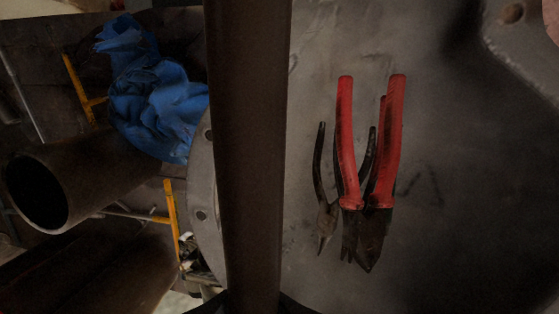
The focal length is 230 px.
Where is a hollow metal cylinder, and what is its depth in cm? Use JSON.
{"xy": [103, 161], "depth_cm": 26.2}
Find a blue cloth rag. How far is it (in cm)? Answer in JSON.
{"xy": [164, 132], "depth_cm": 26.3}
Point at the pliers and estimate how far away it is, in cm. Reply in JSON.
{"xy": [326, 219], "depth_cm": 23.5}
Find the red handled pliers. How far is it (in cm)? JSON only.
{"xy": [368, 249], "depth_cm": 22.5}
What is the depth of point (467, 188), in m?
0.19
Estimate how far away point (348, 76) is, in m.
0.17
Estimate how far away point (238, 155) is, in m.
0.06
